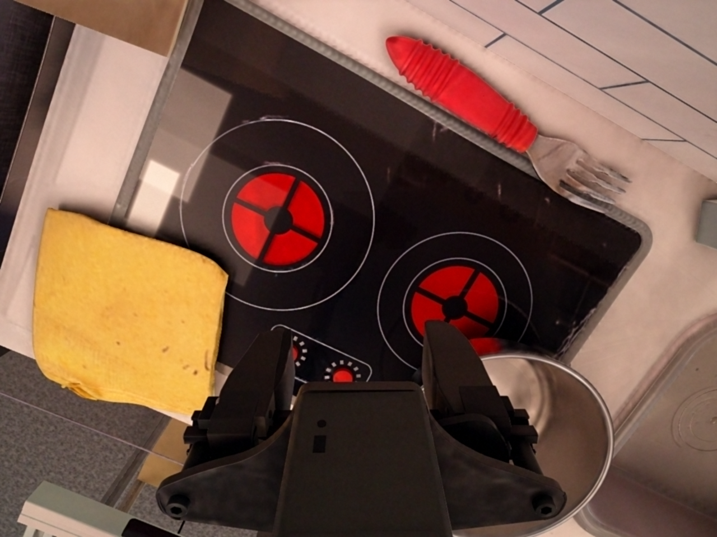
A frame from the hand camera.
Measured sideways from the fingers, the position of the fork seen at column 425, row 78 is 33 mm right.
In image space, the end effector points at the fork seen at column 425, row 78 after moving up.
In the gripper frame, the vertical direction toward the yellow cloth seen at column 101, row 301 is down.
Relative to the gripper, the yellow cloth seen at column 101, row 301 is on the left.
